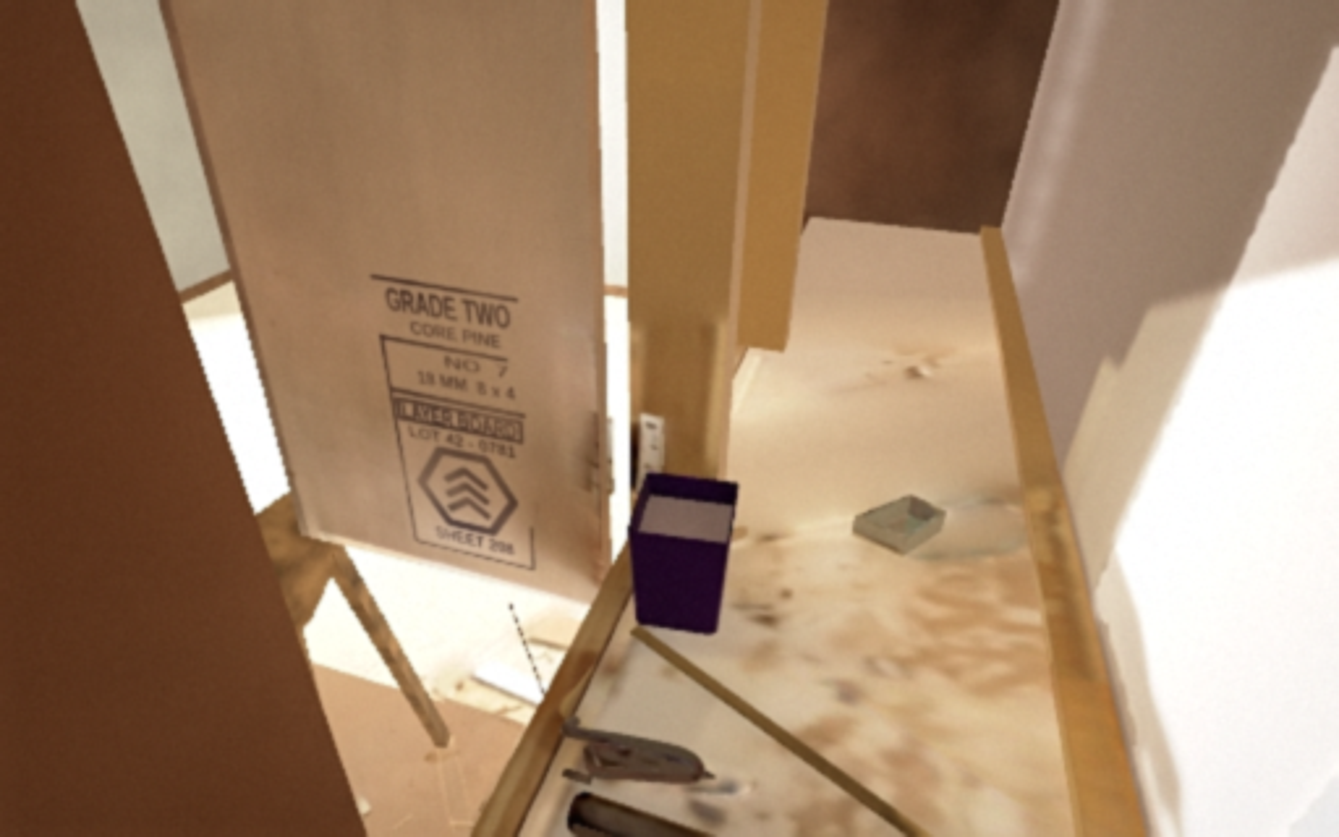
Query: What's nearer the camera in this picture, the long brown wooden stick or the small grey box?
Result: the long brown wooden stick
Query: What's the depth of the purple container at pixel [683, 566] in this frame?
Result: 544 mm
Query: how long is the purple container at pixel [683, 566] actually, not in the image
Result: 117 mm
